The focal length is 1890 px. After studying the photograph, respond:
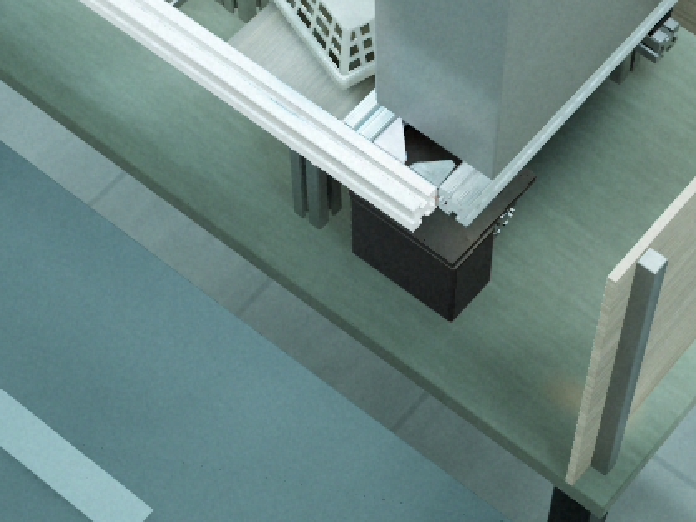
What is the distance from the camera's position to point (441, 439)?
274.1cm

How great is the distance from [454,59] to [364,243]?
0.300 meters

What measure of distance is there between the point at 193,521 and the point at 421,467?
9.27 inches

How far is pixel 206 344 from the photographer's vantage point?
6.536 ft

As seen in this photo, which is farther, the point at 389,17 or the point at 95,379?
the point at 95,379

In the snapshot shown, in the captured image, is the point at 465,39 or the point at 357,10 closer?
the point at 465,39

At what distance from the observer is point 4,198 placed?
6.854 ft

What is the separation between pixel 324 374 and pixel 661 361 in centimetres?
96.2

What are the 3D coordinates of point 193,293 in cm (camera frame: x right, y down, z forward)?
(-16.5, 3.5, 202.4)

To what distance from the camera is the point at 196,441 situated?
1935mm

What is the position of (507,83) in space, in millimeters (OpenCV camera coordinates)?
(149, -165, 1760)

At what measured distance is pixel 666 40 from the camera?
2061 millimetres

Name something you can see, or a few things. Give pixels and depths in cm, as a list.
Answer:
- white plastic basket [349,4]: 197.2 cm

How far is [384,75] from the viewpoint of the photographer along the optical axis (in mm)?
1888

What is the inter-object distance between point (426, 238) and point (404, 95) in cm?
14.6

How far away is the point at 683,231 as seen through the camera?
5.386ft

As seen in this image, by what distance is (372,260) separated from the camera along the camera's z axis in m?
2.020
